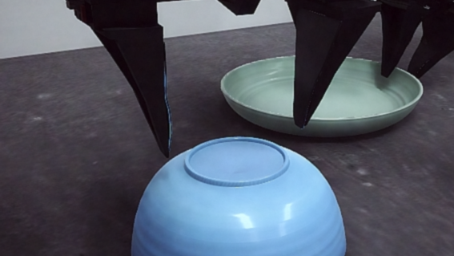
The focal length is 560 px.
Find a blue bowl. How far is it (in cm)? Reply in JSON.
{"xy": [224, 245], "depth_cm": 29.2}
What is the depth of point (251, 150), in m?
0.35
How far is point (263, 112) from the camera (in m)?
0.49
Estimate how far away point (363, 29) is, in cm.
30.9
